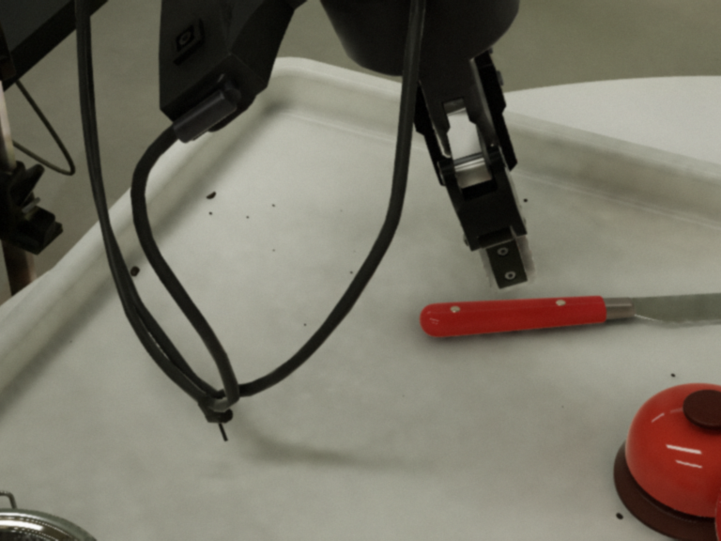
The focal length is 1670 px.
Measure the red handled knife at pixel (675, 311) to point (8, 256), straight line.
35.3 cm
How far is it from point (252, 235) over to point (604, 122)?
21.7 cm
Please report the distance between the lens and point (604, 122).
92.1 cm
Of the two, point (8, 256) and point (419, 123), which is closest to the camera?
Point (419, 123)
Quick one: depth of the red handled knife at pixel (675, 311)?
78.2 cm
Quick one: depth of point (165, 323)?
78.5 cm
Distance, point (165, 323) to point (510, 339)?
16.1 cm
